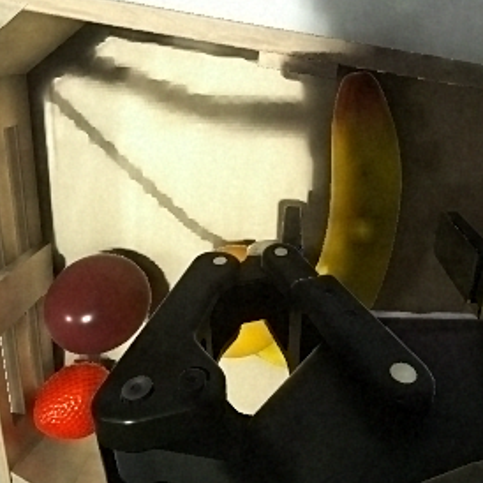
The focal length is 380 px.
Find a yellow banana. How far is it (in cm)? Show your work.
Position in the image: (355, 127)
Edges: (331, 187), (399, 194)
Size in the image = √((399 − 331)² + (194 − 187)²) = 68 px
True size ≈ 3.3 cm
Depth = focal length × true size / size in the image = 380 × 3.3 / 68 = 18.4 cm
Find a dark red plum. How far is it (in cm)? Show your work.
Position in the image: (92, 284)
Edges: (97, 253), (97, 354)
Size in the image = 354 − 253 = 101 px
True size ≈ 5.2 cm
Depth = focal length × true size / size in the image = 380 × 5.2 / 101 = 19.6 cm
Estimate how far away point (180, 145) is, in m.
0.204
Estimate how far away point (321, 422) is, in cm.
6.9
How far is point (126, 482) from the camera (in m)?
0.073
